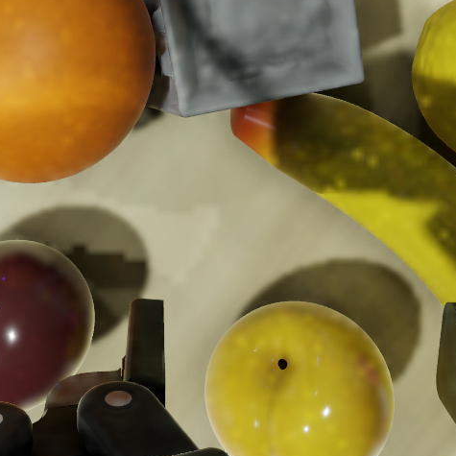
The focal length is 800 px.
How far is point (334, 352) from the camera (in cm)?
24.2
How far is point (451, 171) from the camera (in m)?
0.26
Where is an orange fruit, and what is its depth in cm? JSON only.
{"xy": [29, 82], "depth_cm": 19.8}
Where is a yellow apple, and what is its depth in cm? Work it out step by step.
Location: (285, 418)
Opposite edges: (207, 369), (392, 419)
Apparent size = sqrt((392 - 207)^2 + (419 - 369)^2) = 192 px
Physical size: about 6.0 cm
Depth = focal length * physical size / apparent size = 800 * 6.0 / 192 = 25.0 cm
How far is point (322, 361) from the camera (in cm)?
24.0
